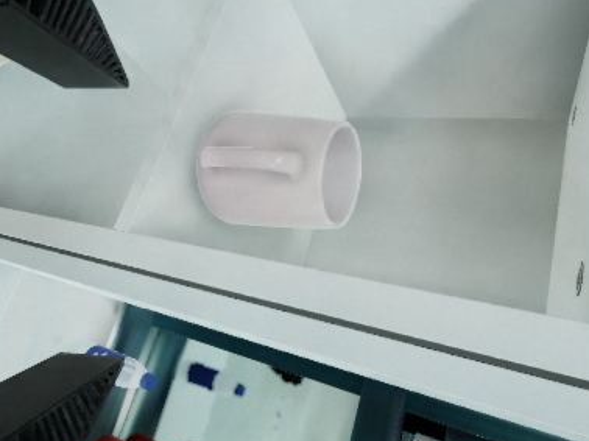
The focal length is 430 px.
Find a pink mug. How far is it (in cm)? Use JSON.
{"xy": [260, 172], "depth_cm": 27.2}
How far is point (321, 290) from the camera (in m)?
0.191
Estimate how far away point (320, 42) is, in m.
0.425
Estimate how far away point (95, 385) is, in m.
0.146
